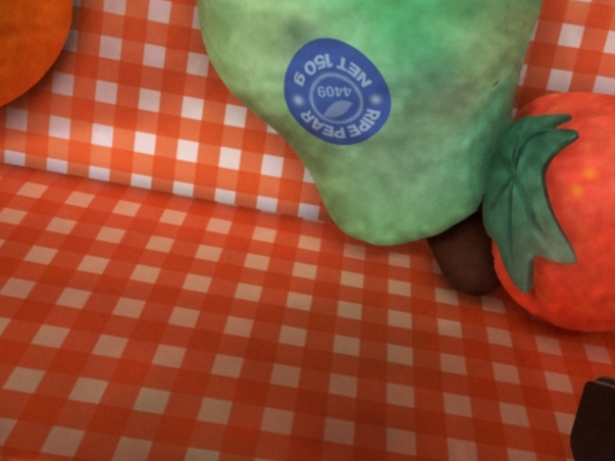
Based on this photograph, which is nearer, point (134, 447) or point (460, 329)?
point (134, 447)

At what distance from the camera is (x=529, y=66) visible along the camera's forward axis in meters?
0.194

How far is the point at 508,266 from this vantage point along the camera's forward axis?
0.168 meters

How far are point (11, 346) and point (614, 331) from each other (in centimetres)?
12.7

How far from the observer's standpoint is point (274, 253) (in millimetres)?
189

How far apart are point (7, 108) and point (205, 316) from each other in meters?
0.081

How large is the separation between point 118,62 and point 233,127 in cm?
3.2

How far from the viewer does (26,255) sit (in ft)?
0.568

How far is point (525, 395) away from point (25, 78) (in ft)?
0.413

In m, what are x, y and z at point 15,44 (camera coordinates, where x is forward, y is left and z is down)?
(0.172, 0.061, -0.038)

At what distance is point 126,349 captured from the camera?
15.2 centimetres

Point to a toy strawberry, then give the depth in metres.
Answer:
(579, 205), 0.153 metres

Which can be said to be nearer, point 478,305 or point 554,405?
point 554,405

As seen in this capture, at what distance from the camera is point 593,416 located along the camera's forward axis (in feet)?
0.310

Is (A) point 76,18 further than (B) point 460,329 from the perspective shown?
Yes

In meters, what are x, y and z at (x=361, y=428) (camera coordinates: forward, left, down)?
(0.143, -0.009, 0.034)

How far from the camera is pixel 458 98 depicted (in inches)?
5.89

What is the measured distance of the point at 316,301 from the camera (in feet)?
0.574
